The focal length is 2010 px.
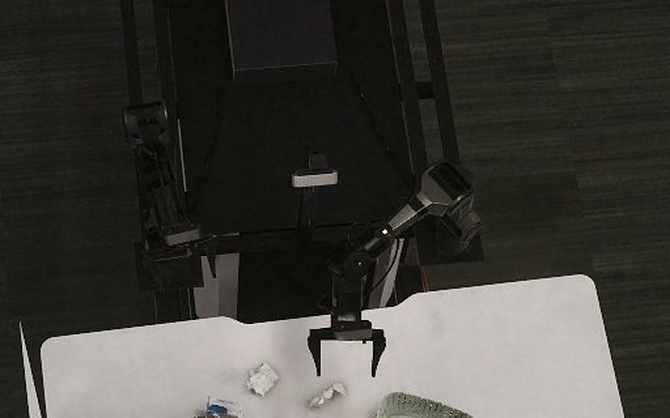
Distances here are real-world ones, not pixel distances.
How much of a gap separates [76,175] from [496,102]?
113.3cm

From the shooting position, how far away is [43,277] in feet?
16.739

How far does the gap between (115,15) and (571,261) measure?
139.1 centimetres

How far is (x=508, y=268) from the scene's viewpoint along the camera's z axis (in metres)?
5.190

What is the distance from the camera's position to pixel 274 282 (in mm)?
4647

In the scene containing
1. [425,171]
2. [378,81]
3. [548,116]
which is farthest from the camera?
[548,116]

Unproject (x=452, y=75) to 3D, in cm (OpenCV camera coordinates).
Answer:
(31.5, -36.1, 541.9)

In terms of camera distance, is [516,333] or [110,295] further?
[110,295]

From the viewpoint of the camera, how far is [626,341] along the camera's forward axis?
5124 mm

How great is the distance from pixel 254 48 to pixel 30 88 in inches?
41.05

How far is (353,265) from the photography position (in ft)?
12.641

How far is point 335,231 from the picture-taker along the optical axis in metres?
4.405

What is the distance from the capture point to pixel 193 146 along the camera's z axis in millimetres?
4458

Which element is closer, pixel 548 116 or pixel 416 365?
pixel 416 365

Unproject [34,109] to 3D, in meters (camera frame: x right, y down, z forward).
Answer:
(-0.790, -0.263, 5.301)

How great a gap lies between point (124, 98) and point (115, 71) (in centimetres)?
8.6

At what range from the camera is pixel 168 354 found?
13.923 ft
